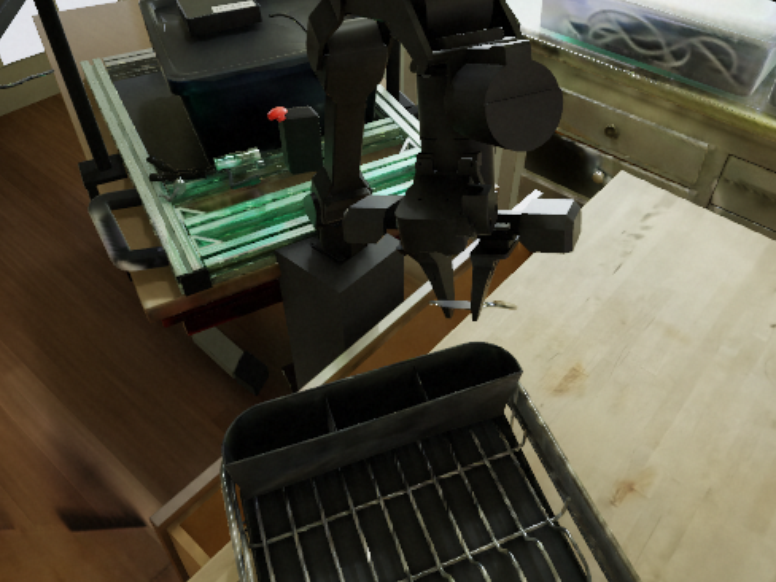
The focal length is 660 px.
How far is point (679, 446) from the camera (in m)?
0.81
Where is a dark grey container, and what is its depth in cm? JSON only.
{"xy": [401, 417], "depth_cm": 66.3}
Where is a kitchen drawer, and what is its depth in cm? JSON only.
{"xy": [576, 113], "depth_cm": 166.4}
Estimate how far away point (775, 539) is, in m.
0.73
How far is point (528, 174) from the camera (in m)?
1.89
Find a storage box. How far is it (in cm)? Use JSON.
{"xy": [585, 24], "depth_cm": 161.4}
